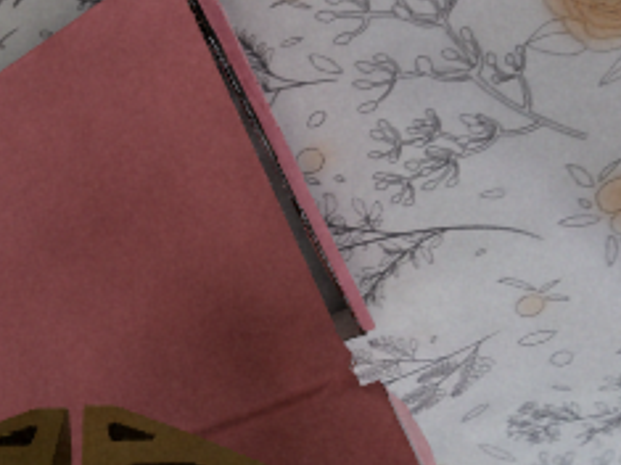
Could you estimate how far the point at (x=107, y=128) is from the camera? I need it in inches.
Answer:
6.3in
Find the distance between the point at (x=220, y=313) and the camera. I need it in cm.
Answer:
13.5cm
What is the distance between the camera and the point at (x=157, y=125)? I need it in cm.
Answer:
15.7cm
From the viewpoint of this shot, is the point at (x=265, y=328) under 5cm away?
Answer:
no
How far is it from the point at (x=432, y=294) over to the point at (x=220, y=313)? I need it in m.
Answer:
0.118m
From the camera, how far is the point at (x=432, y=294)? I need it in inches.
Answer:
9.4in
